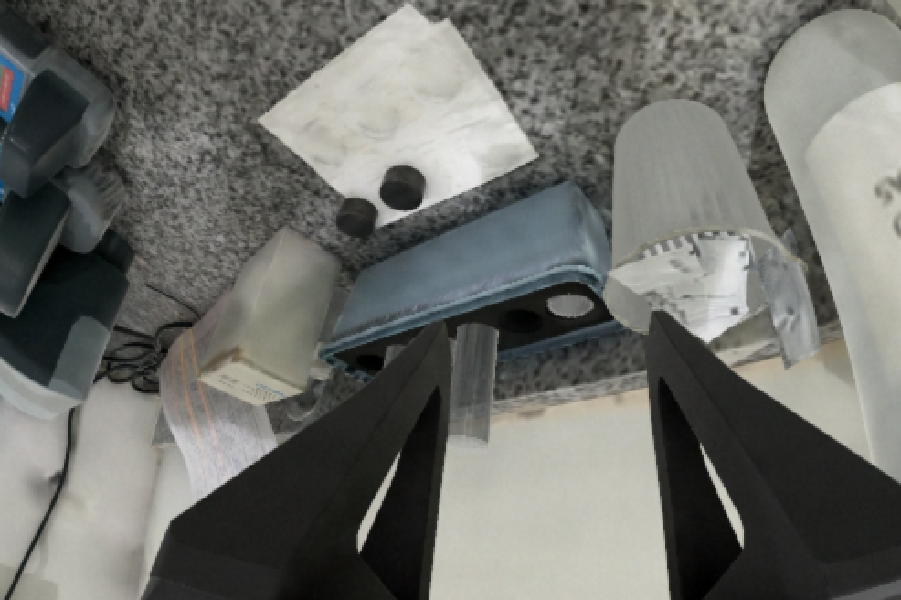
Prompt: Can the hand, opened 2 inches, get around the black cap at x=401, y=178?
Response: yes

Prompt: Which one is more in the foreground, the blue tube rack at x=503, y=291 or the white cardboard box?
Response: The blue tube rack, it seems.

